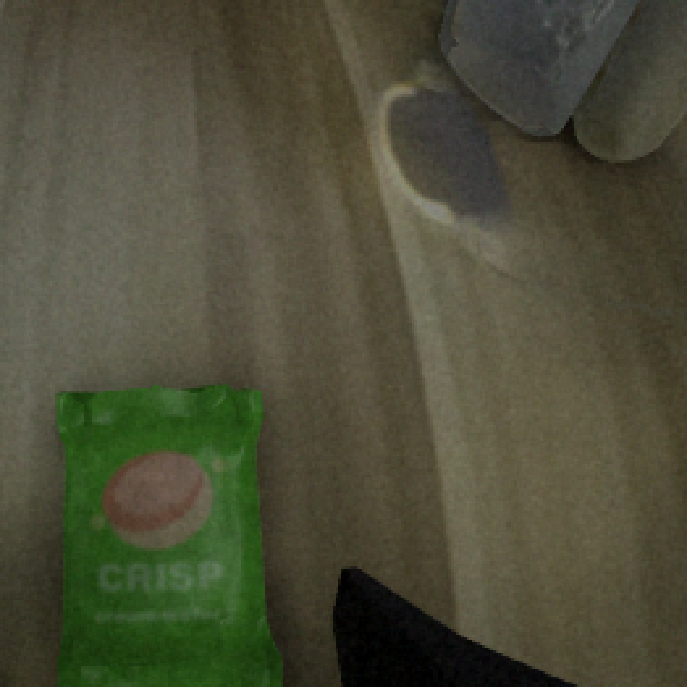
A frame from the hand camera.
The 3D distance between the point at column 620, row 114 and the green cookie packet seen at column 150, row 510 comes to 20.1 centimetres.
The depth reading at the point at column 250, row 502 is 13.6 centimetres.
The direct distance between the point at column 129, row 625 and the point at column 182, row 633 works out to 1.1 centimetres.
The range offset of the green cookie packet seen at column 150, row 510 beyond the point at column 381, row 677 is 3.3 centimetres.
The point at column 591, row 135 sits 21.9 centimetres from the camera.
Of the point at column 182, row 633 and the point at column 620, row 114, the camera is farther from the point at column 620, row 114.
